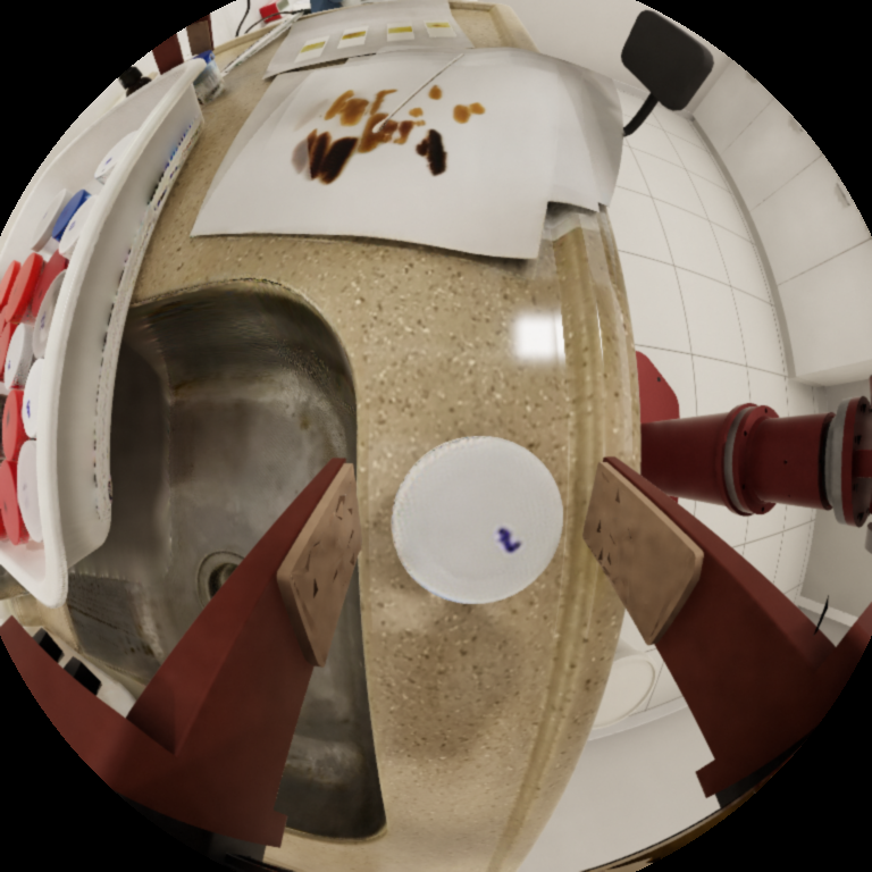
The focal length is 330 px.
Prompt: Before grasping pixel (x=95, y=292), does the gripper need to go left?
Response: Yes.

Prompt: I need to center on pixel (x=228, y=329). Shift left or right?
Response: left

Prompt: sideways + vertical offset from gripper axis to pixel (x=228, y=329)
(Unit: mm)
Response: left 149 and up 50

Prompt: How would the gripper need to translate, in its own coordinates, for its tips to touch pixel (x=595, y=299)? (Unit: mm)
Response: right 57, up 57 and forward 64

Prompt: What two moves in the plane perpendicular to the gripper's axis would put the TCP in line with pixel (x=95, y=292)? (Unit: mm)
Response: left 189 and up 82

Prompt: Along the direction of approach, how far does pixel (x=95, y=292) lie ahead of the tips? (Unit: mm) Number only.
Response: 45

